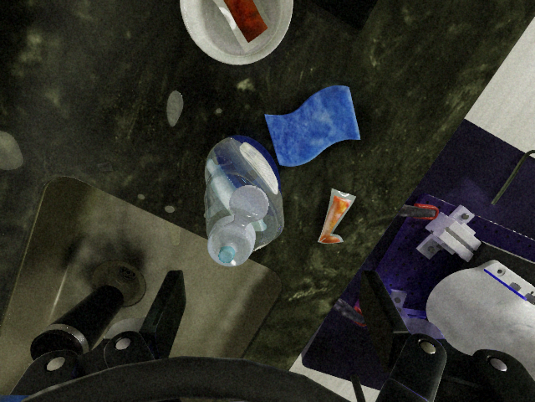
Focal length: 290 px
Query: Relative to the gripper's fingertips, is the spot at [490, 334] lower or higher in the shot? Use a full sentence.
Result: The spot at [490, 334] is lower in the shot.
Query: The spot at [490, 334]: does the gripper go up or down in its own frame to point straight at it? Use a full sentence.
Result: For pointing at the spot at [490, 334], the required vertical shift in the tool frame is down.
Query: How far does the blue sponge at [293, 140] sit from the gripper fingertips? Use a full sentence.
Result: From the end effector fingertips to the blue sponge it is 9.9 inches.
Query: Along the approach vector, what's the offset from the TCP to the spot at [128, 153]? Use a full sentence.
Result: Ignoring sideways offset, the spot at [128, 153] is ahead of the fingertips along the gripper's axis by 10.5 inches.
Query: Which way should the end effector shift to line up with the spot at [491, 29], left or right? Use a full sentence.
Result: In the photo, the spot at [491, 29] is found to the right of the gripper.
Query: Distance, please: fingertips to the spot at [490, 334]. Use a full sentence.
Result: Measured from the fingertips, the spot at [490, 334] is 17.1 inches away.
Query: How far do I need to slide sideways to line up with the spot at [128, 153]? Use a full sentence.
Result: With respect to the gripper tips, the lateral displacement of the spot at [128, 153] is 7.6 inches to the left.
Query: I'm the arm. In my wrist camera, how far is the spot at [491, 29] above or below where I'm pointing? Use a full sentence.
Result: On the wrist cam picture, the spot at [491, 29] is away from where the fingers aim, vertically, by 5.5 inches up.
